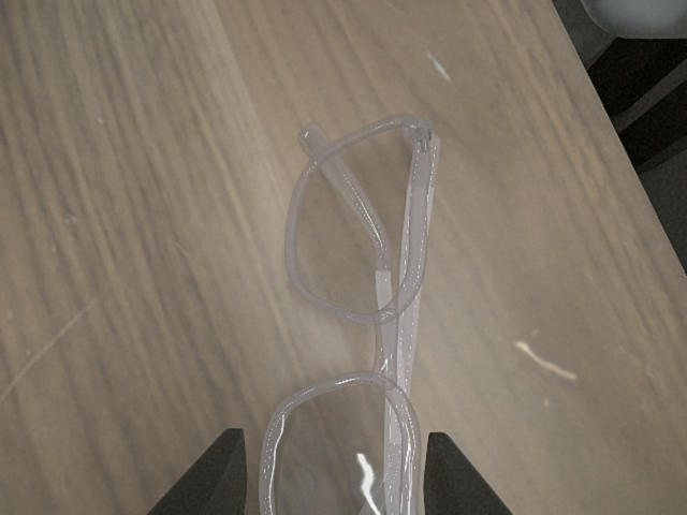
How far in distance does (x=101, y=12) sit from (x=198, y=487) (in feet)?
0.577

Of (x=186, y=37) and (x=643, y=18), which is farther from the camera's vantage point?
(x=643, y=18)

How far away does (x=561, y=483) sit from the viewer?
0.177m

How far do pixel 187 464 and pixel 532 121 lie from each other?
153 millimetres

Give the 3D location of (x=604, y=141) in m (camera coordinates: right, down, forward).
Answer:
(0.086, -0.038, 0.197)

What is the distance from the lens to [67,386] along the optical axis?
179 millimetres

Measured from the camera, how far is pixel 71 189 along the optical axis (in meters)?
0.190

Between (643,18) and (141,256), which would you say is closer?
(141,256)

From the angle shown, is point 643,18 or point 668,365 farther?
point 643,18

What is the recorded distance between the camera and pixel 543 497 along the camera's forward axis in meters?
0.176

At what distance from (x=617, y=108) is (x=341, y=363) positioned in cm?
80.2

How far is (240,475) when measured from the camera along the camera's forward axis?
10.4 cm

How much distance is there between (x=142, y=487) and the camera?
0.174 meters

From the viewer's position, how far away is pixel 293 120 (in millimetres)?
196

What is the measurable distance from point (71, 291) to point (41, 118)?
58 mm

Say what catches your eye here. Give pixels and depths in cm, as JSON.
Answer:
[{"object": "clear glasses", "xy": [385, 175], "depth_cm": 16.4}]

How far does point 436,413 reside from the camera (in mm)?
180

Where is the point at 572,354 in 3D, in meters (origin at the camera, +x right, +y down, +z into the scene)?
(0.071, 0.030, 0.184)
